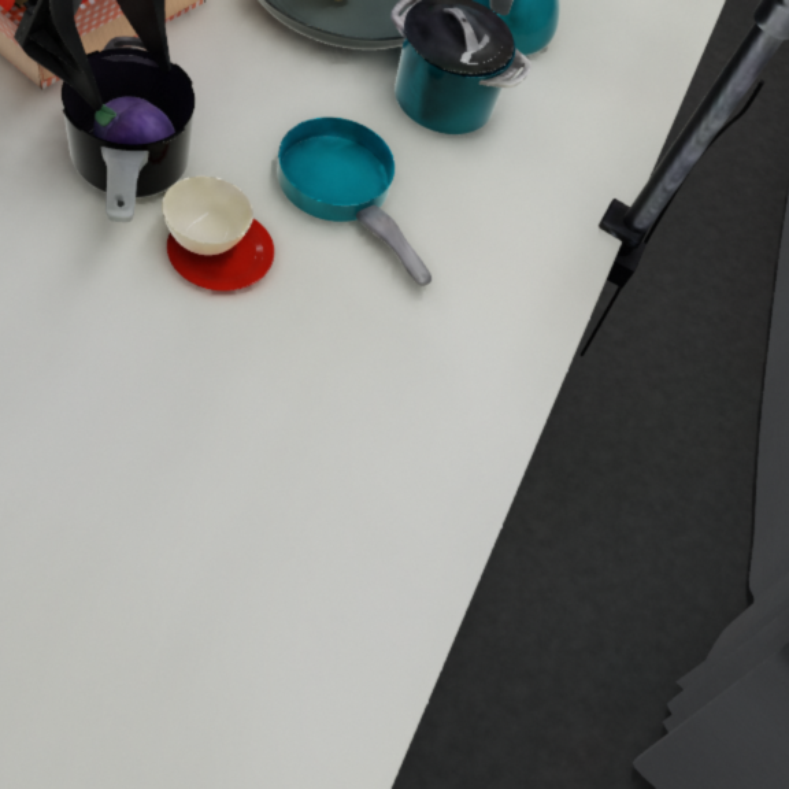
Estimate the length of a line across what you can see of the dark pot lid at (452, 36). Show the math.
Physical size ≈ 11.2 cm
Opposite edges: (406, 36), (512, 36)
Size in pixels = 512 − 406 = 106 px
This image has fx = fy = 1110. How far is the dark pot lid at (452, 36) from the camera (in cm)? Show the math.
Distance = focal length × physical size ÷ size in pixels = 1110 × 11.2 ÷ 106 = 117.3 cm
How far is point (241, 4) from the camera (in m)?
1.20
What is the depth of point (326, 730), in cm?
80.3
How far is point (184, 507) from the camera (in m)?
0.87
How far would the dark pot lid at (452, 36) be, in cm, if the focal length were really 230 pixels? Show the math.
Distance = focal length × physical size ÷ size in pixels = 230 × 11.2 ÷ 106 = 24.3 cm
